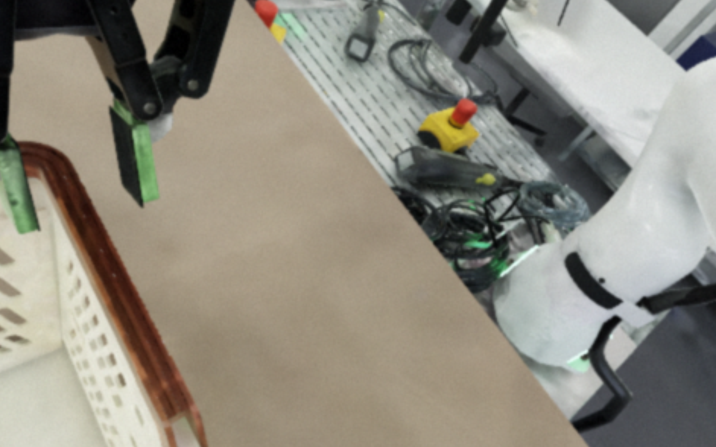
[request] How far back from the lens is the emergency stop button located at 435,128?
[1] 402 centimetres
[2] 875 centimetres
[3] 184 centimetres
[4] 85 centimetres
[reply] 4
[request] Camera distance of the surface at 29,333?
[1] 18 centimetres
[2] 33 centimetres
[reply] 2
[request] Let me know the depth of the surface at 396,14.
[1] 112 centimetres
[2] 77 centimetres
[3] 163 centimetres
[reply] 1
